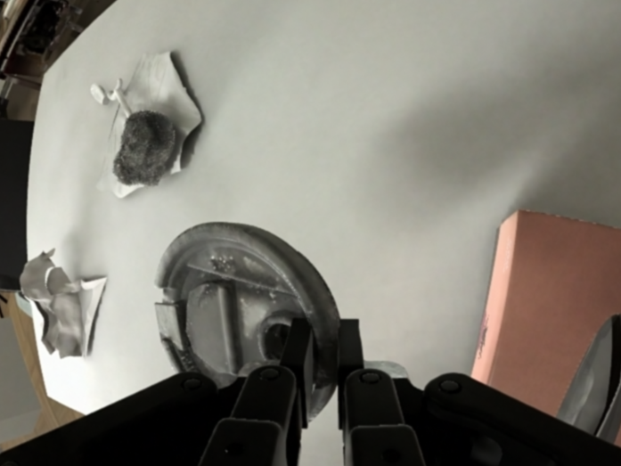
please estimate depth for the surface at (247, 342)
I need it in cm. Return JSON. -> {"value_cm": 13.3}
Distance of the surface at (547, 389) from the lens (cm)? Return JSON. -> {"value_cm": 12.0}
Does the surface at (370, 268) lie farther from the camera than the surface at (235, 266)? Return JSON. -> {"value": true}
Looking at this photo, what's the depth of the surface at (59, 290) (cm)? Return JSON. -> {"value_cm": 46.5}
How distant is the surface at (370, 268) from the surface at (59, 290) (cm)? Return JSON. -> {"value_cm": 49.6}
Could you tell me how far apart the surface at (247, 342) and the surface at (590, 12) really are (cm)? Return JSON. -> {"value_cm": 38.3}
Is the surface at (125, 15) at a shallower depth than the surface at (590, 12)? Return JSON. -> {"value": false}
